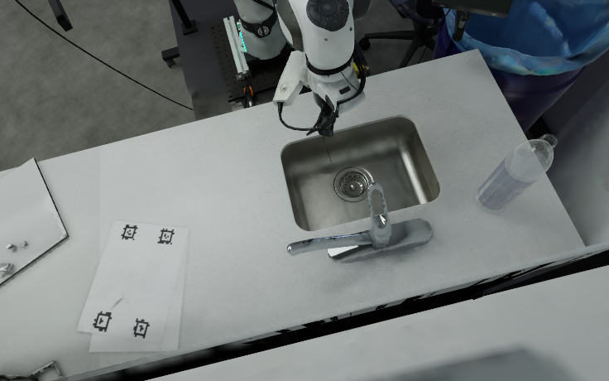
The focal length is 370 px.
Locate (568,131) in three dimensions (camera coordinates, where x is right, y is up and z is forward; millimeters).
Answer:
(1104, 248, 1528)

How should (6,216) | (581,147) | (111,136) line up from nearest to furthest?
(6,216)
(581,147)
(111,136)

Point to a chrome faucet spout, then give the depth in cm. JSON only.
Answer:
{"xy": [302, 245], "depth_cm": 75.6}

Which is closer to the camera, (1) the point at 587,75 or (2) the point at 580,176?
(2) the point at 580,176

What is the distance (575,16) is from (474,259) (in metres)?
1.034

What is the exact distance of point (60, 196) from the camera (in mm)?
1033

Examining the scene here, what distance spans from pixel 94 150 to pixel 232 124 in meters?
0.416

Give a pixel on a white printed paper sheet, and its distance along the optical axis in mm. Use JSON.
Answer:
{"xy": [141, 282], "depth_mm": 907}

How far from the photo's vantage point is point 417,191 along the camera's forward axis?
42.43 inches

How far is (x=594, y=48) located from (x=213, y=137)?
3.721ft

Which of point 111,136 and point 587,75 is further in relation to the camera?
point 111,136

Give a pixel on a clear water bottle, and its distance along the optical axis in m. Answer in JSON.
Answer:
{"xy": [521, 160], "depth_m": 0.672}

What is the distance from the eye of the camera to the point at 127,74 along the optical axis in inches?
92.52

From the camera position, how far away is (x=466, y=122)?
38.62 inches

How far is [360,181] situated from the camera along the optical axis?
1144 mm

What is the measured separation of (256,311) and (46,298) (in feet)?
1.772

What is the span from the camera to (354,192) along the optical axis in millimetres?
1136

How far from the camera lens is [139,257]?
0.933 meters

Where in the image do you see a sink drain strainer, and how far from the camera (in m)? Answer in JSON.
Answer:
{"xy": [352, 186], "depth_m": 1.121}

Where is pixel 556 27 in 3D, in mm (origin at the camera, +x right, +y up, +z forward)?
(930, 600, 1348)

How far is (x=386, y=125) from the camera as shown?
1.071m
